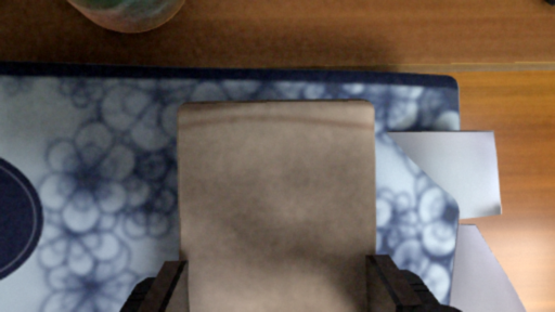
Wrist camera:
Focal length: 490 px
The z-distance from the camera to the spot at (89, 166) is 8.0 in.
From where the picture was taken, the spot at (155, 230) is about 8.0 in away.
The picture puts the spot at (386, 9) at a depth of 10.6 in.
